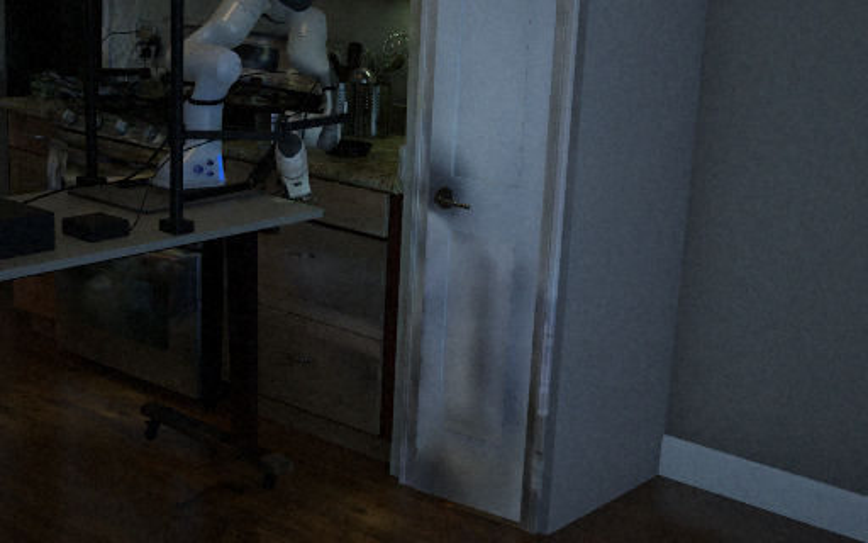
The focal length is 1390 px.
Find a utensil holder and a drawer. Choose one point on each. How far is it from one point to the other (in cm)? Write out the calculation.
Utensil holder: pixel (360, 131), depth ≈ 463.5 cm
Drawer: pixel (336, 372), depth ≈ 425.4 cm
Gap in the image plane ≈ 77.8 cm
Depth gap = 463.5 − 425.4 = 38.1 cm
Distance = √(gap in the image plane² + depth gap²) = √(77.8² + 38.1²) = 86.6 cm
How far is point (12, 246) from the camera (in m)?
3.165
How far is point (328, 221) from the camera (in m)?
4.158
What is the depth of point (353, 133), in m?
4.688
